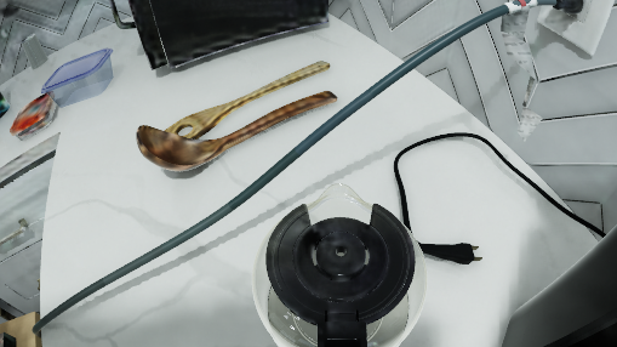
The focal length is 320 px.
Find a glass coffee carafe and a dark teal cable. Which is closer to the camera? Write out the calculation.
Glass coffee carafe: at (308, 291), depth ≈ 18.5 cm
Dark teal cable: at (516, 24), depth ≈ 21.6 cm
Comparison: 18.5 < 21.6
Answer: glass coffee carafe
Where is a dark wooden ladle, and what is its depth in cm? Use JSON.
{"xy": [187, 157], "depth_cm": 37.9}
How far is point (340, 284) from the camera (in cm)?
18.8
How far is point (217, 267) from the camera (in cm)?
29.8
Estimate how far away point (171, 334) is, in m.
0.255
